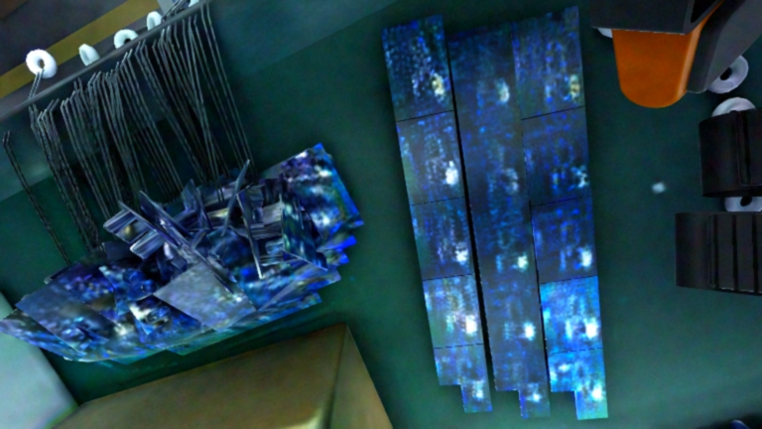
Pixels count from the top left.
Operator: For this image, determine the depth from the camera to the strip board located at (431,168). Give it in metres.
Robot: about 0.141 meters
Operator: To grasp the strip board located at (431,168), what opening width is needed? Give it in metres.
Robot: about 0.027 meters
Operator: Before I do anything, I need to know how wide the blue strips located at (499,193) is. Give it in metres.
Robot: about 0.027 meters
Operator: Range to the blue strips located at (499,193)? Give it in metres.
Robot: about 0.141 meters
